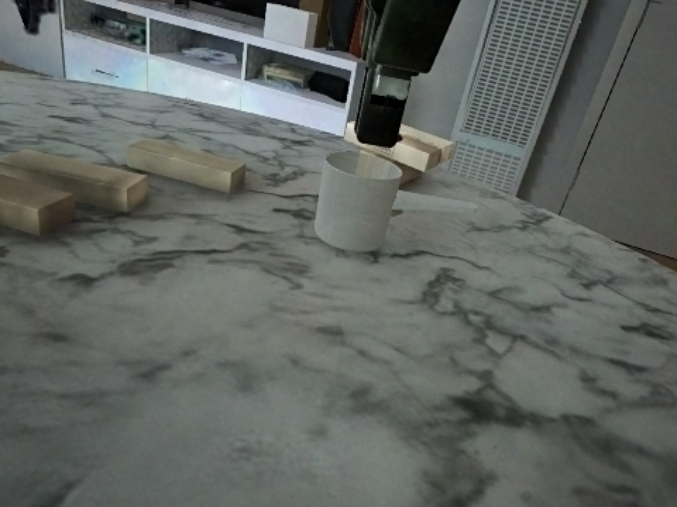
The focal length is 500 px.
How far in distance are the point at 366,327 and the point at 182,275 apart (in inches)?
3.65

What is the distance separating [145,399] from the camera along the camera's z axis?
176mm

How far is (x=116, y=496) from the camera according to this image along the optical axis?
14.4 centimetres

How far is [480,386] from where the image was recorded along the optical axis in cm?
21.1

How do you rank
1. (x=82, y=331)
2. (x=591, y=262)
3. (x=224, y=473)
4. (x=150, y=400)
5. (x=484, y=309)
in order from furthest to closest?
(x=591, y=262), (x=484, y=309), (x=82, y=331), (x=150, y=400), (x=224, y=473)

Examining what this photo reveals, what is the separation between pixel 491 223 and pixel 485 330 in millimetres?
151

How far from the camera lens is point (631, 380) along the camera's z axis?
232 mm

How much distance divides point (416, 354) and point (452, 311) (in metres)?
0.046

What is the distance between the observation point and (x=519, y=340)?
0.246m

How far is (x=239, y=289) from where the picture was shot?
24.4 centimetres

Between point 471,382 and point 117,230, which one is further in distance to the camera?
point 117,230

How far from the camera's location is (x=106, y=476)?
0.149 metres

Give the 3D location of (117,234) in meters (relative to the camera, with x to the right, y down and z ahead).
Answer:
(-0.116, -0.010, 0.270)

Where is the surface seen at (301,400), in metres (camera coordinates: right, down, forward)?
(-0.014, 0.055, 0.187)

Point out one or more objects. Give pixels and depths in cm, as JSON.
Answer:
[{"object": "measuring cup", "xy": [343, 195], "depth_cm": 27.9}]

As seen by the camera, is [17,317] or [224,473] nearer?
[224,473]

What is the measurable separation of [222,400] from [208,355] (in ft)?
0.082

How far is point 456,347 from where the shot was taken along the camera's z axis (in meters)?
0.232
